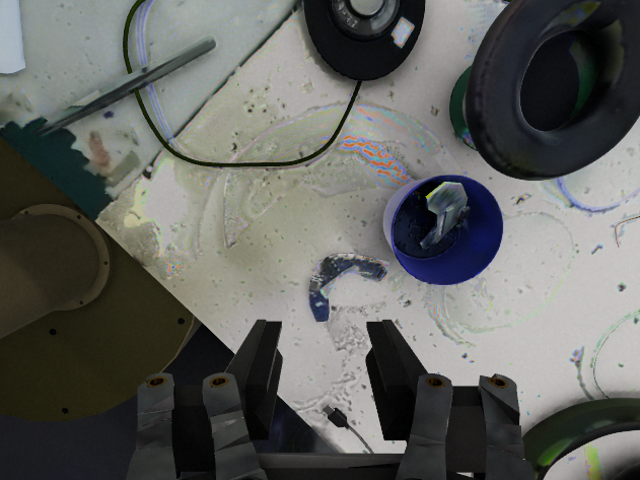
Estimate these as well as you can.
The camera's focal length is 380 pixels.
depth of the grey angular scrap at <448, 214>	232 millimetres
distant one of the grey metal tweezers at <59, 122>, the black usb plug at <334, 418>	the black usb plug
the spot at pixel <24, 16> distance from lens	240 millimetres
the blue curved band at <336, 271> range from camera	269 millimetres
camera range gap the spot at pixel <211, 360> over the spot at pixel <255, 201>	819 millimetres
true distance the spot at pixel <526, 283> to the blue curved band at <336, 271>	140 millimetres
